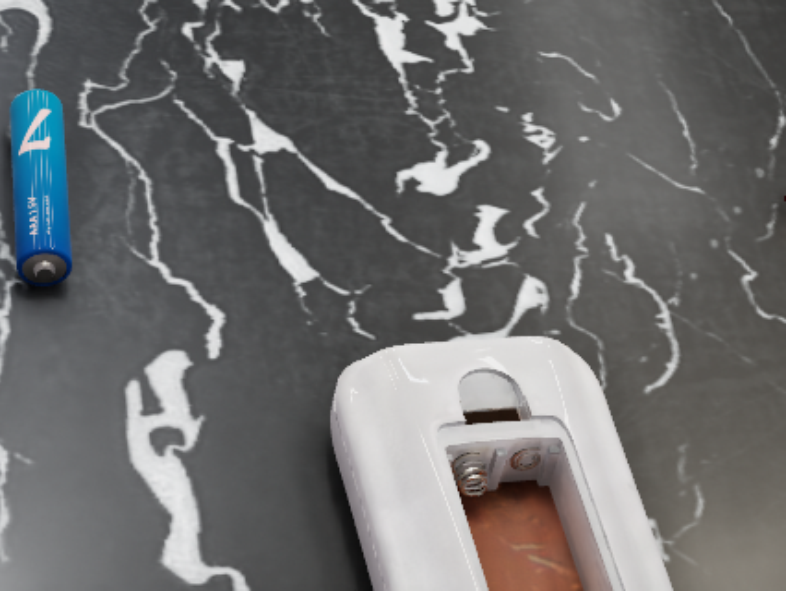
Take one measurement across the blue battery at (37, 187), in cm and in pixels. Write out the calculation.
Actual size ~ 1.0 cm
Edge pixels: (13, 188), (67, 186)
Size in the image = sqrt((67 - 13)**2 + (188 - 186)**2) = 54 px
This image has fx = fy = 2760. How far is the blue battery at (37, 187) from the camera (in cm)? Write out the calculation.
Distance from the camera = focal length * actual size / size in the image = 2760 * 1.0 / 54 = 51.1 cm
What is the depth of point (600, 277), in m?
0.54
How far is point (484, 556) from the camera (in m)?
0.48
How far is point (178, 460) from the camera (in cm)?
49.3
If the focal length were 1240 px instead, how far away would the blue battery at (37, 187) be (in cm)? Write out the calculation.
Distance from the camera = focal length * actual size / size in the image = 1240 * 1.0 / 54 = 23.0 cm
